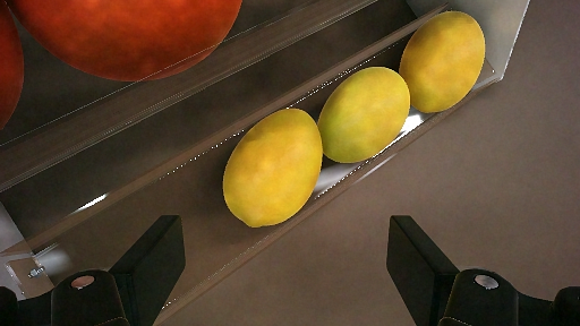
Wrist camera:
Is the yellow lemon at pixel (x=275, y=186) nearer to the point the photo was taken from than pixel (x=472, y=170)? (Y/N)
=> Y
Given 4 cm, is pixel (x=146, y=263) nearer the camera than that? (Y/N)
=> N
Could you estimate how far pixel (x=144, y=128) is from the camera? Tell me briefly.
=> Pixel (x=144, y=128) lies at roughly 22.0 cm from the camera.
